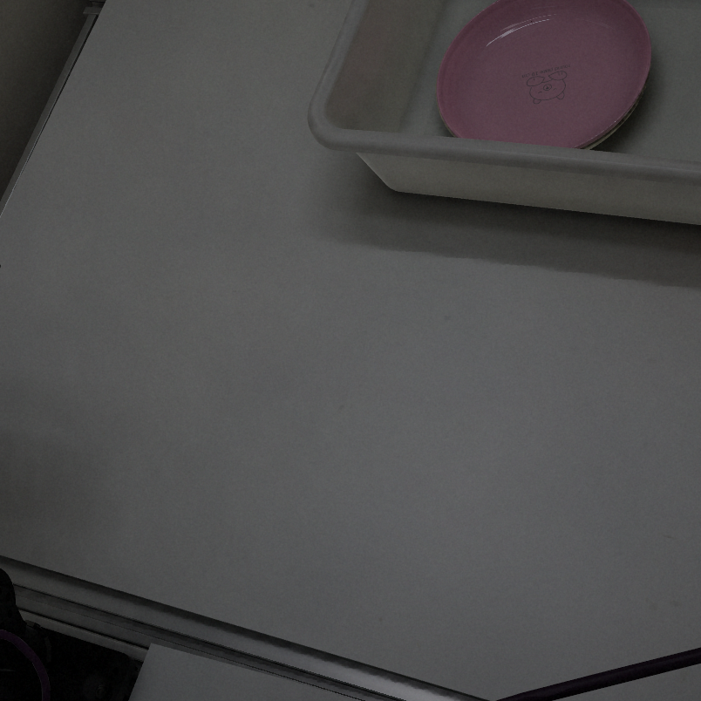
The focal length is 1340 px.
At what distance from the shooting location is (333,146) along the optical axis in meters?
1.149

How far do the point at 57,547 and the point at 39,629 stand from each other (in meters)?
0.093

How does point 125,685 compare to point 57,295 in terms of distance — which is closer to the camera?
point 125,685

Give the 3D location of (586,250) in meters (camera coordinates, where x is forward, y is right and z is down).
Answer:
(1.168, 0.205, -0.087)

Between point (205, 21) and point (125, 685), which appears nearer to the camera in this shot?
point (125, 685)

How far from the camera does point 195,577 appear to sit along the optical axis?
1.145m

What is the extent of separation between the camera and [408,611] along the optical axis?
3.520 feet

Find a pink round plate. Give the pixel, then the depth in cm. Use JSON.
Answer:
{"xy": [487, 85], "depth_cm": 126.8}

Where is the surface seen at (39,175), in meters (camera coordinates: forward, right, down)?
(1.413, -0.329, -0.185)

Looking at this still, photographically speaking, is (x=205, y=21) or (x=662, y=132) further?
(x=205, y=21)

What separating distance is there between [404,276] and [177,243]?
244 mm

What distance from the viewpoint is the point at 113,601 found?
3.851ft

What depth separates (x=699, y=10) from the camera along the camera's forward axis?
1239mm

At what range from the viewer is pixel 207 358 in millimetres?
1242

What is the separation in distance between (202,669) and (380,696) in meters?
0.147

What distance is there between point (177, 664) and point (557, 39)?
66.6cm

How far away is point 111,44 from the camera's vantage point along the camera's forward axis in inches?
57.83

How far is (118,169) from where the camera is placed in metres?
1.382
